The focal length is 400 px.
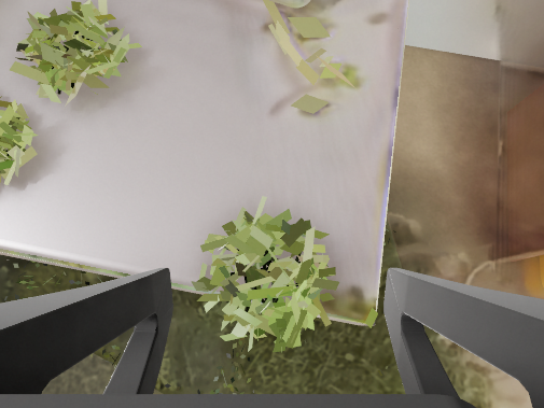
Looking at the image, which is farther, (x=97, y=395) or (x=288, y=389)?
(x=288, y=389)

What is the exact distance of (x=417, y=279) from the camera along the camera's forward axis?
0.090 m

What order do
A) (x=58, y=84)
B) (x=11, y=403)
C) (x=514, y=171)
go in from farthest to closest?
(x=514, y=171) > (x=58, y=84) > (x=11, y=403)

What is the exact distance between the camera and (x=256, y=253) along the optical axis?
0.144 metres

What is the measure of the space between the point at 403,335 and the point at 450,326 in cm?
2.6

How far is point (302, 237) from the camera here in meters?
0.156

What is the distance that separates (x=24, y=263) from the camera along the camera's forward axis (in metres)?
0.804

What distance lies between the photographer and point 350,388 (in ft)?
2.717

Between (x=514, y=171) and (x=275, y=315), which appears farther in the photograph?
(x=514, y=171)

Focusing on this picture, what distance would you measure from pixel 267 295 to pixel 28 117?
5.15 inches

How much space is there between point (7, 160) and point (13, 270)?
2.553 feet

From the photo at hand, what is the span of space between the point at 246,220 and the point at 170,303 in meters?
0.049

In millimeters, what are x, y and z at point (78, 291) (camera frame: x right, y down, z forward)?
(-35, 16, 73)

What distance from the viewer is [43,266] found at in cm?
81.1

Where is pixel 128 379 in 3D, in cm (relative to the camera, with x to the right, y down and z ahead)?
(-3.3, 4.0, 9.1)

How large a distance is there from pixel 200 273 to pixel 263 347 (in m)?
0.753

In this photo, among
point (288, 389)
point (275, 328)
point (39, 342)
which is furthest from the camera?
point (288, 389)

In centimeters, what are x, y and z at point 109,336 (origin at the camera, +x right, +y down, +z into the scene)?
(-3.0, 2.5, 7.4)

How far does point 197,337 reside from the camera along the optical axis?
2.846 feet

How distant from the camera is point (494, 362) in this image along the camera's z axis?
6.2cm

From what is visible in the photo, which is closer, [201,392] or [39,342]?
[39,342]

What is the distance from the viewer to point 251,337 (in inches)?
5.46

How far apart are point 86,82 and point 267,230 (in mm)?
106
